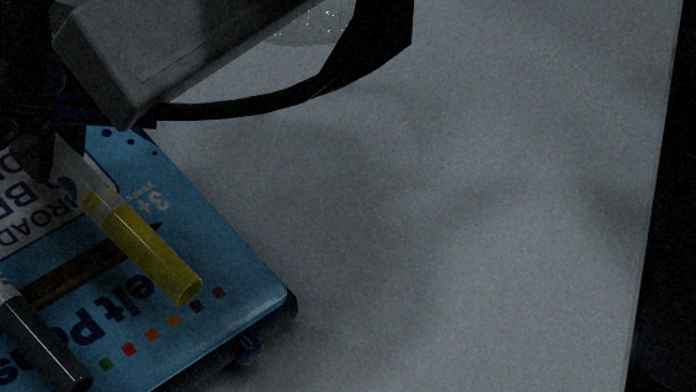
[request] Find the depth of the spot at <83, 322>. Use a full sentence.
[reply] The distance from the camera to the spot at <83, 322> is 59.9 centimetres.
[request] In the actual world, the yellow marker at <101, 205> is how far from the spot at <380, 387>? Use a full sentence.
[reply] A straight line from the yellow marker at <101, 205> to the spot at <380, 387> would be 13.8 centimetres long.
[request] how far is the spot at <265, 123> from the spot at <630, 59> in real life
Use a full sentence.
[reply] The spot at <265, 123> lies at a distance from the spot at <630, 59> of about 19.6 centimetres.
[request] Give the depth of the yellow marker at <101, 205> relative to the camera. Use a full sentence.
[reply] The picture puts the yellow marker at <101, 205> at a depth of 60.1 centimetres.
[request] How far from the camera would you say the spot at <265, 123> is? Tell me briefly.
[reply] The camera depth at the spot at <265, 123> is 70.3 centimetres.
